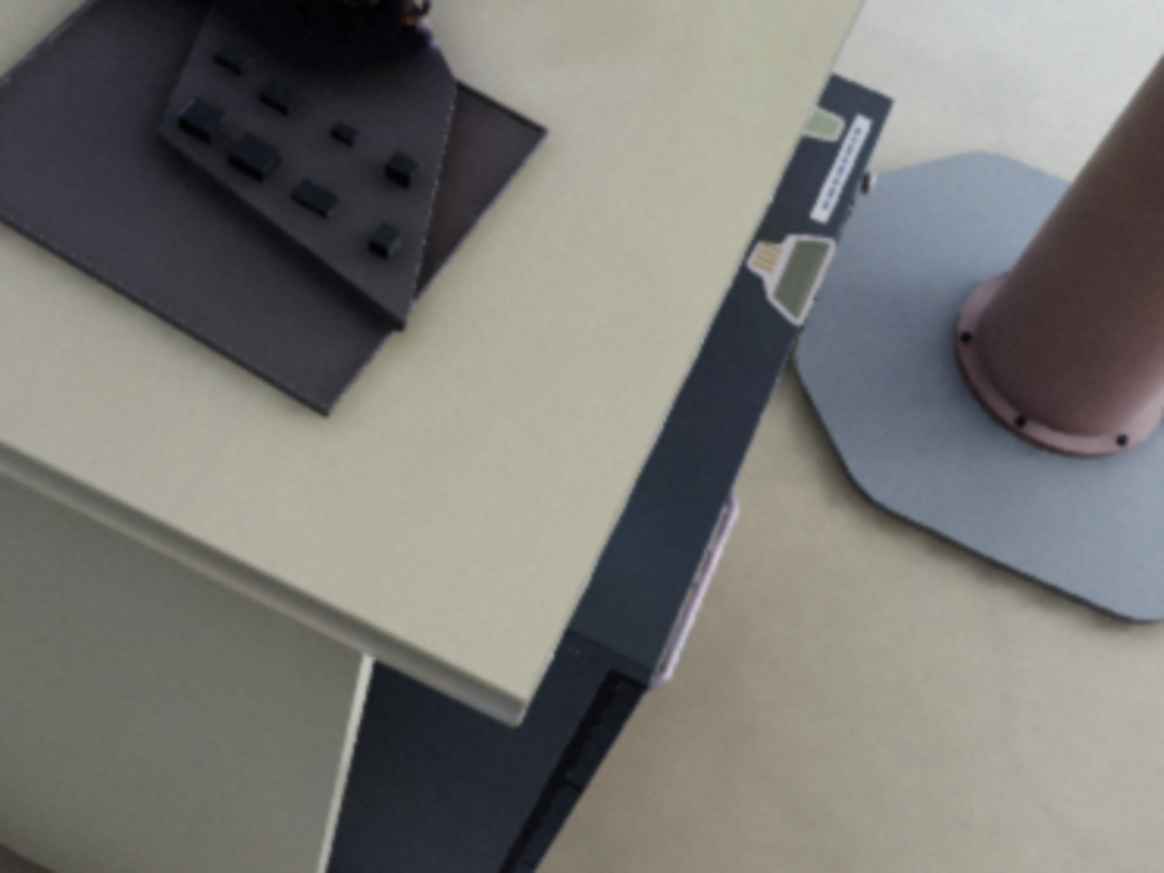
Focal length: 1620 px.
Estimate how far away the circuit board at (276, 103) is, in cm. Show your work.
Physical size ~ 11.4 cm
Endpoints: (185, 64), (437, 174)
Apparent size = sqrt((437 - 185)**2 + (174 - 64)**2) = 275 px
Distance = focal length * physical size / apparent size = 1620 * 11.4 / 275 = 67.2 cm
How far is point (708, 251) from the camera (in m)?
0.665
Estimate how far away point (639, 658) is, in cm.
73.4
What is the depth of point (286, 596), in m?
0.564
